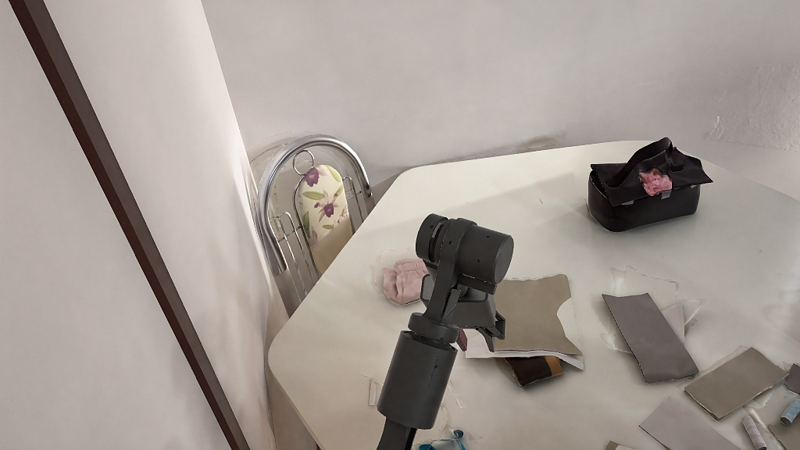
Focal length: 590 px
Any idea how wide the brown fabric rectangle at column 752, row 374 is?
Answer: 0.08m
Tell me how long the black handbag at column 676, row 181 is, end to end.
Answer: 0.26m
How far away from the viewer does the folded grey fabric at column 654, row 358 sit?
Answer: 1.08m
Depth comparison between the black handbag at column 676, row 181 and the chair at column 319, row 220: which is farther?
Answer: the chair
